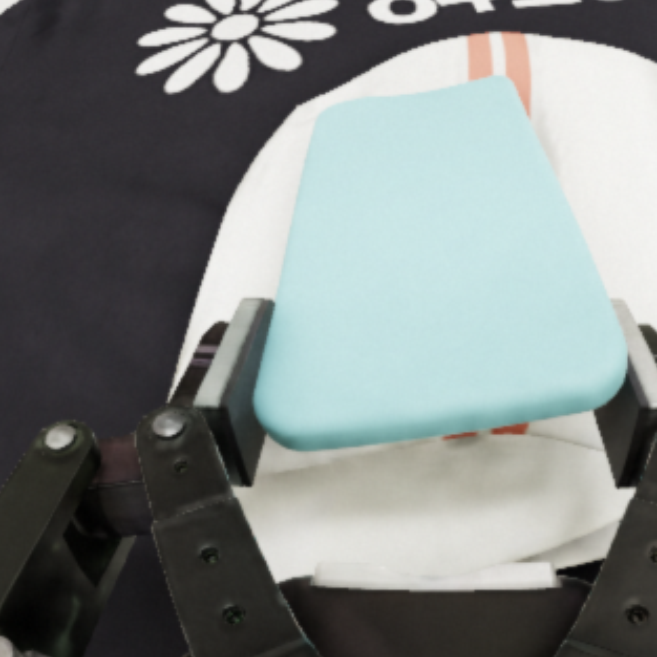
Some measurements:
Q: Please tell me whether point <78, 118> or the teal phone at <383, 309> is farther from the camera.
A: That's point <78, 118>.
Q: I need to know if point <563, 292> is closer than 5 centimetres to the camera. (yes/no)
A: no
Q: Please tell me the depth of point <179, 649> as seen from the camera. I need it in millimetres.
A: Roughly 148 millimetres.
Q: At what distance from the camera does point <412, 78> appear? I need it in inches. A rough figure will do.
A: 8 inches or so.
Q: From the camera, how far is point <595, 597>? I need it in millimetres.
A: It's about 60 millimetres away.
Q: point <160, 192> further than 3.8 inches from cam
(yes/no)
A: yes
